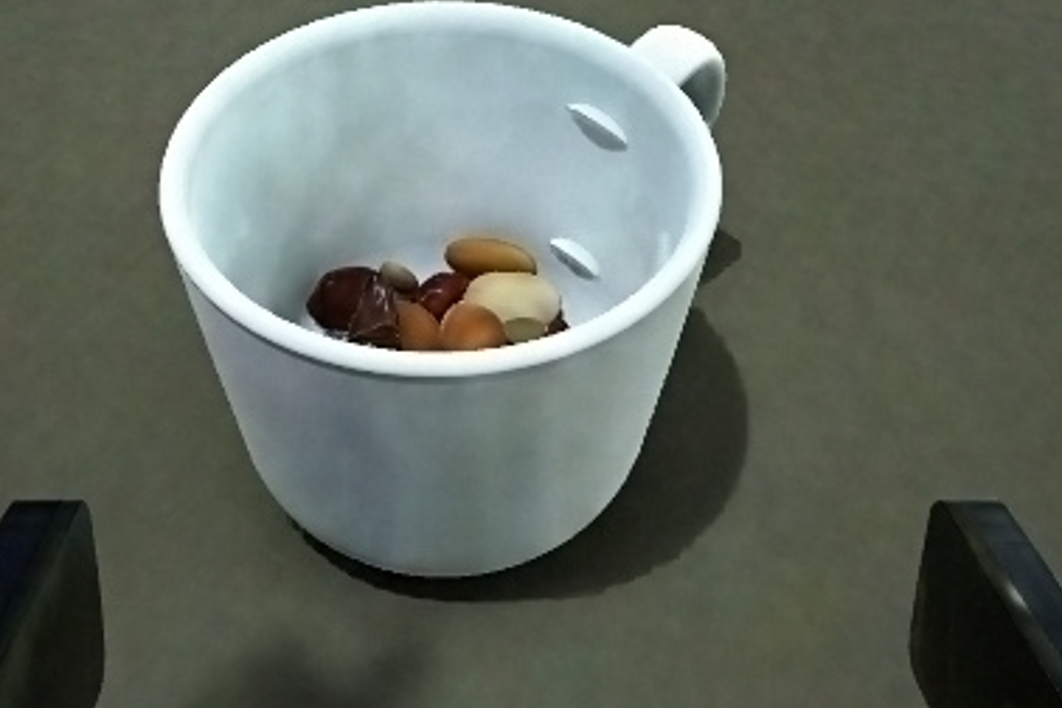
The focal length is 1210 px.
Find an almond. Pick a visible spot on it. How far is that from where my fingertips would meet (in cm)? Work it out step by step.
Where the fingertips would meet: pixel (499, 499), depth ≈ 14.1 cm
Almond: pixel (479, 257), depth ≈ 25.3 cm
Forward = object depth − fingertip depth = 25.3 − 14.1 = 11.2 cm
Right of the fingertips ≈ 0.0 cm
Down from the fingertips ≈ -2.7 cm
Distance = √(forward² + right² + down²) = √(11.2² + 0.0² + (-2.7)²) = 11.5 cm
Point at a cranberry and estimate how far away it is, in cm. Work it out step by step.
Pixel: (332, 302)
Opposite edges: (321, 328), (352, 267)
Span in the image = √((352 − 321)² + (328 − 267)²) = 68 px
Real span ≈ 1.4 cm
Distance from the camera = focal length × real span ÷ span in the image = 1210 × 1.4 ÷ 68 = 24.9 cm
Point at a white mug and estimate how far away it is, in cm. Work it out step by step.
Pixel: (245, 192)
Opposite edges: (431, 575), (445, 3)
Span in the image = √((445 − 431)² + (575 − 3)²) = 572 px
Real span ≈ 10.4 cm
Distance from the camera = focal length × real span ÷ span in the image = 1210 × 10.4 ÷ 572 = 22.0 cm
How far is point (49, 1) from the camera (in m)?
0.362
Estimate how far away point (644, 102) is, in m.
0.213
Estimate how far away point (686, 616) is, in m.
0.219
